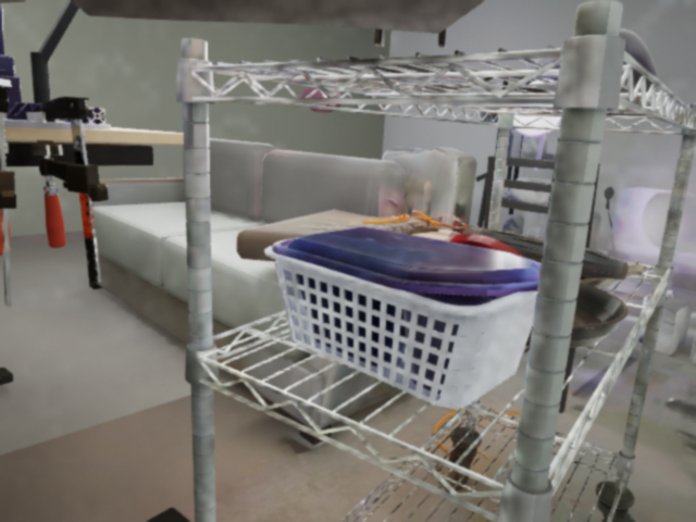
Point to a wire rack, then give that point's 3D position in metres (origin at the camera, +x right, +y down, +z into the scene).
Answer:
[575,85], at (0.134, -0.104, 0.311)

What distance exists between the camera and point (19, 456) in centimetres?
147.4

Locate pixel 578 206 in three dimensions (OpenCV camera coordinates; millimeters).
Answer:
(143, -34, 329)

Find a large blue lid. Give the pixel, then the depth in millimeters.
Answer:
[344,256], 537 millimeters

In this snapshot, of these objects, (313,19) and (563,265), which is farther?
(313,19)

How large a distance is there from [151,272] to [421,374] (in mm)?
2003

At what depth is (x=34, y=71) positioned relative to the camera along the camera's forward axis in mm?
1212

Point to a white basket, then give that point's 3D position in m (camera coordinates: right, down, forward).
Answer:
[494, 357], at (0.137, 0.090, 0.493)

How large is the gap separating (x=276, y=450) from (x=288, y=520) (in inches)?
11.54

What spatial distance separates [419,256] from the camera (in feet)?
1.76

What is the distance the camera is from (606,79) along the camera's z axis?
12.03 inches

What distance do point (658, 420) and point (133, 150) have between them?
75.74 inches

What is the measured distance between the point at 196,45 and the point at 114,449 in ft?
4.51

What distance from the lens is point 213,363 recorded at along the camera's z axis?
1.869 feet

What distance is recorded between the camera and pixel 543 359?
356 mm

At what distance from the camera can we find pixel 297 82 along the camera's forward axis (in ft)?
2.17

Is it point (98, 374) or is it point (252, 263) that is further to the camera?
point (98, 374)

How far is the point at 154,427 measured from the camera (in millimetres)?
1649

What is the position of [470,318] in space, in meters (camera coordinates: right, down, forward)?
(0.102, 0.048, 0.441)

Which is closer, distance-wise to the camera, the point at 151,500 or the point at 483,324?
the point at 483,324
